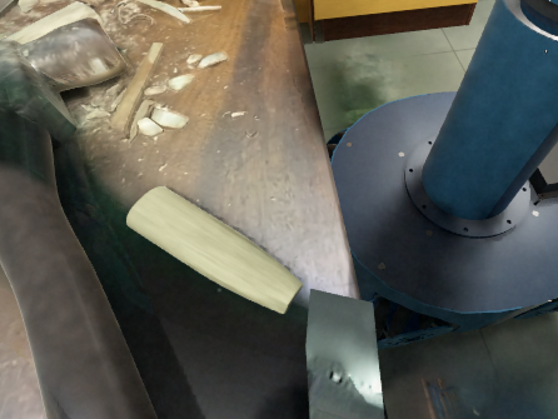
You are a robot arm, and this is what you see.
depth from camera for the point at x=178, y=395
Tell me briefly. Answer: Roughly 14.9 cm from the viewpoint.
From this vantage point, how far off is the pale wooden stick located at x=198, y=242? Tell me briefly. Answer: About 17.0 cm.
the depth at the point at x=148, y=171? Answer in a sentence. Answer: The depth is 20.5 cm.
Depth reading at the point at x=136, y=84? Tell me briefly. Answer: Close to 23.5 cm.
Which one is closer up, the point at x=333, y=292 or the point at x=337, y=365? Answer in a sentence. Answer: Pretty sure it's the point at x=337, y=365.
